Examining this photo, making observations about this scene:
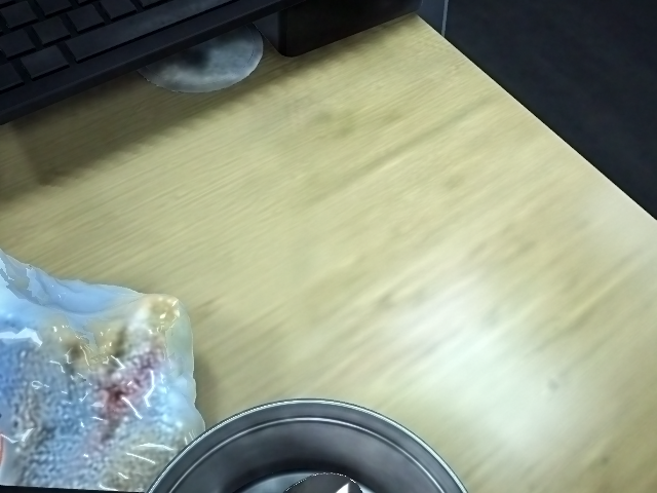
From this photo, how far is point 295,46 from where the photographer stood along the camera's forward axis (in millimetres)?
418

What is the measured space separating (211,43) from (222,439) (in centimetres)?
29.9

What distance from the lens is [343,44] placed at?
0.437 m

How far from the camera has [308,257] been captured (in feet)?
1.121

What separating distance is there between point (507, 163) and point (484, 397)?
0.154 metres

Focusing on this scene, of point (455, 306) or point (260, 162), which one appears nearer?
point (455, 306)

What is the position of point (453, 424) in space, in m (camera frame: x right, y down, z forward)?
(0.059, 0.084, 0.296)

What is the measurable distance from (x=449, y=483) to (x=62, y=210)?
0.842 feet

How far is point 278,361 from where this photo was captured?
30.8 centimetres

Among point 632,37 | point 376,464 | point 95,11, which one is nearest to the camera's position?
point 376,464

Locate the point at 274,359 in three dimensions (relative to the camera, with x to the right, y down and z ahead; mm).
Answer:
(-27, 56, 308)

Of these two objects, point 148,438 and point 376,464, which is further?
point 376,464

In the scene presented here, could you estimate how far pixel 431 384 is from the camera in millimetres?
306

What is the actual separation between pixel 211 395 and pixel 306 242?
9.8cm

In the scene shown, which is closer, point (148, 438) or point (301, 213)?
point (148, 438)

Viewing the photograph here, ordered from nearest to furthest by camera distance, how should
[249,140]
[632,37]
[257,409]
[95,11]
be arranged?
1. [257,409]
2. [95,11]
3. [249,140]
4. [632,37]

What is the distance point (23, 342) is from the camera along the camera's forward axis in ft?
0.717

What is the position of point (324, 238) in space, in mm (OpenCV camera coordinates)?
(-2, -4, 349)

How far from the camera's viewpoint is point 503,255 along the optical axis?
350 mm

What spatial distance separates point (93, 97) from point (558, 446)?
13.16 inches

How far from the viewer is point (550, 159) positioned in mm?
391

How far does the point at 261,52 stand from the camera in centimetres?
42.6

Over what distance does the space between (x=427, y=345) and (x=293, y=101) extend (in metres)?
0.184
